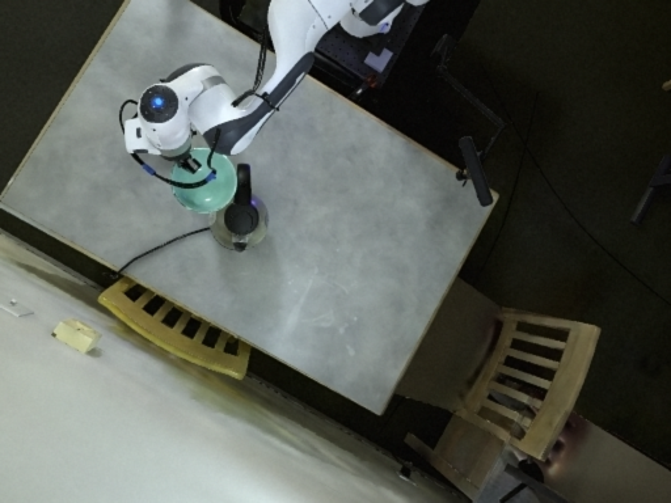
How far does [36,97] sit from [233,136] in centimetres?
162.3

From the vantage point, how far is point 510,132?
9.272ft

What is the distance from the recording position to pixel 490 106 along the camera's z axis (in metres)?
2.81

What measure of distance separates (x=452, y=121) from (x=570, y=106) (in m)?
0.55

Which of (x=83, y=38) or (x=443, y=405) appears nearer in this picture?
(x=443, y=405)

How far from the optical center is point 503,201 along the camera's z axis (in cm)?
281.0

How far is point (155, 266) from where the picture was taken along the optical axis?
1807mm

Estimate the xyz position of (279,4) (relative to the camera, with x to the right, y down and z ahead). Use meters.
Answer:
(-0.100, -0.443, 1.184)

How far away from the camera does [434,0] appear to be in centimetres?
200.7

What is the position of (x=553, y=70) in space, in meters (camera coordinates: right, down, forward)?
(0.951, -0.791, 2.873)

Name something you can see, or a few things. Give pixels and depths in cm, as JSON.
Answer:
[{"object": "wooden chair", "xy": [437, 375], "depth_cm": 224.6}]

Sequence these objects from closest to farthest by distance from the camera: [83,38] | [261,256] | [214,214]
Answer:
[214,214] → [261,256] → [83,38]

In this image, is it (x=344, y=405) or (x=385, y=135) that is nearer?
(x=385, y=135)

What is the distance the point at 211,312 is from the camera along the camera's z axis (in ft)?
6.01

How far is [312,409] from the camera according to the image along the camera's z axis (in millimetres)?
2576

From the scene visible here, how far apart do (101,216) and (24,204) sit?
0.650 feet

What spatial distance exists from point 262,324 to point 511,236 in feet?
4.52

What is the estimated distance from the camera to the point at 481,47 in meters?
2.81
